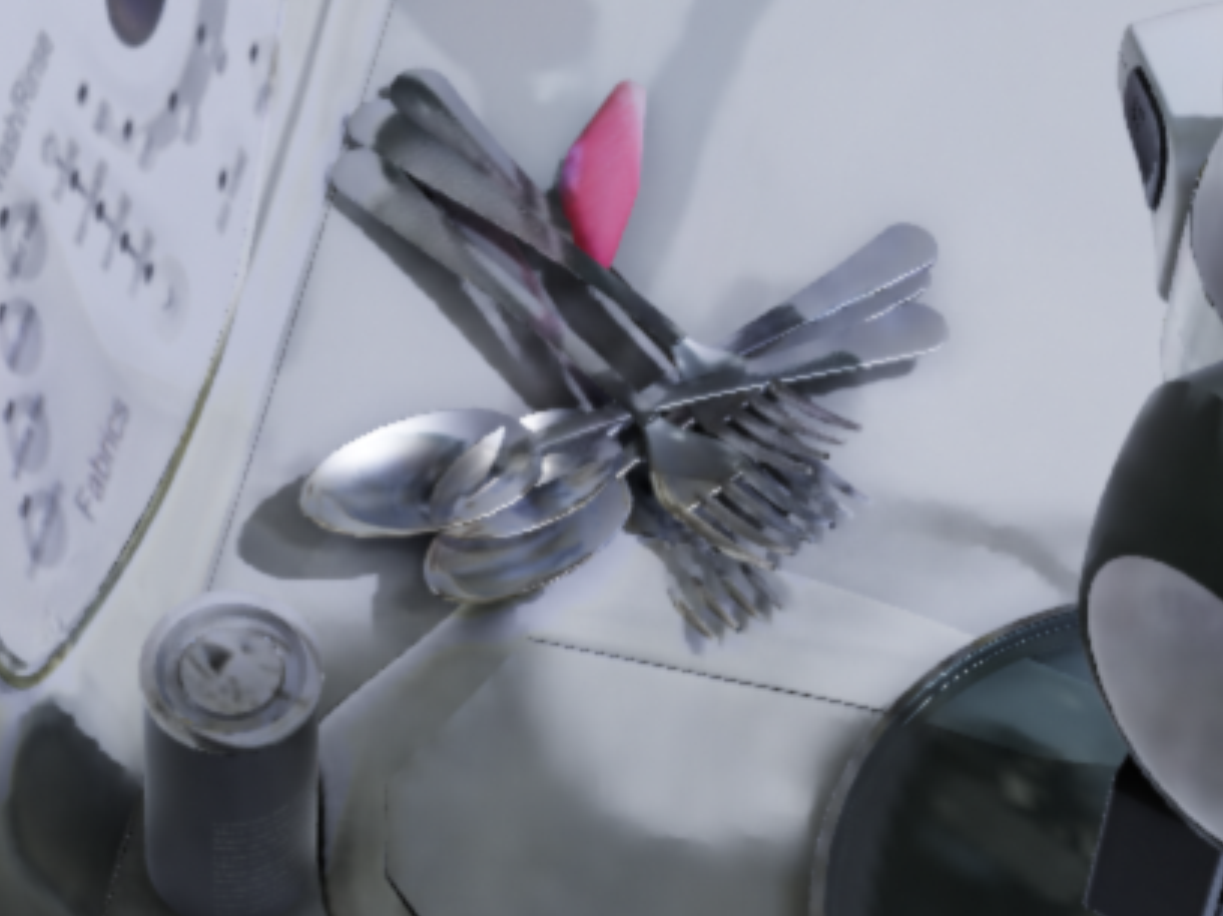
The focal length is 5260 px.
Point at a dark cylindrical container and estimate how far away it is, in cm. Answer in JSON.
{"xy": [244, 830], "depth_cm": 123.6}
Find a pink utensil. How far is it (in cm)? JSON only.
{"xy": [608, 145], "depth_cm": 139.1}
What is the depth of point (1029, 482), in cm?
135.6
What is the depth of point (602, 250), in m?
1.37
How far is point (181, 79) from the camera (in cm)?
132.3
